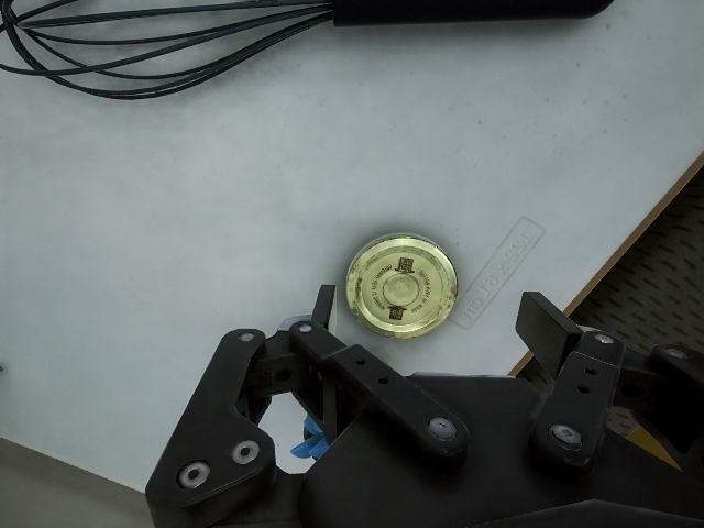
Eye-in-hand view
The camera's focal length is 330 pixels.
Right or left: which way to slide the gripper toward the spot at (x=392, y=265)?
left
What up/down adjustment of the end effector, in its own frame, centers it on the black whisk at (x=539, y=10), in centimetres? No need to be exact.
12 centimetres up
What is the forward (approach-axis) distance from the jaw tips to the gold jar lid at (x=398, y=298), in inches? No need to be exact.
~1 inch
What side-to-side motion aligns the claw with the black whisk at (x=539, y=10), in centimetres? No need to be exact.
4 centimetres to the right
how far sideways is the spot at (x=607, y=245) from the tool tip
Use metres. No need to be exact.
0.11 metres to the right
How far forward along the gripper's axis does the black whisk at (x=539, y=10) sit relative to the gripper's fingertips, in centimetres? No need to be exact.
~2 centimetres
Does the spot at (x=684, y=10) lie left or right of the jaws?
right
